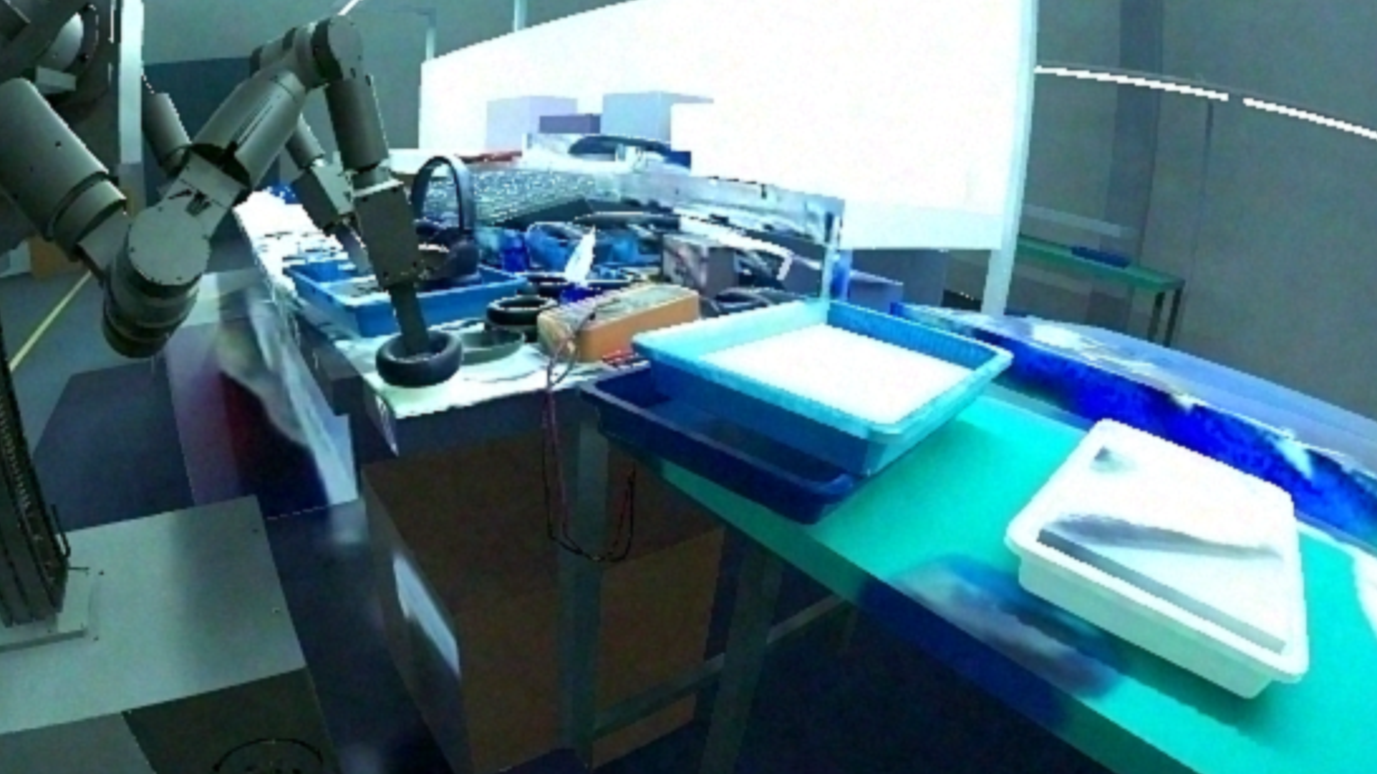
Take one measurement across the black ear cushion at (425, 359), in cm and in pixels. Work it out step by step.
Real size ≈ 8.2 cm
Opposite edges: (376, 359), (463, 359)
Size in pixels = 463 − 376 = 87 px
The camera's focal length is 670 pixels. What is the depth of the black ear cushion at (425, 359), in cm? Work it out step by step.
Depth = focal length × real size ÷ size in pixels = 670 × 8.2 ÷ 87 = 63.1 cm
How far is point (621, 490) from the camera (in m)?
1.09
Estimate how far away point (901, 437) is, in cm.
41.1
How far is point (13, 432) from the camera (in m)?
0.73
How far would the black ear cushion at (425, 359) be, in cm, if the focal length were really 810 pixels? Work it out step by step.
Depth = focal length × real size ÷ size in pixels = 810 × 8.2 ÷ 87 = 76.3 cm
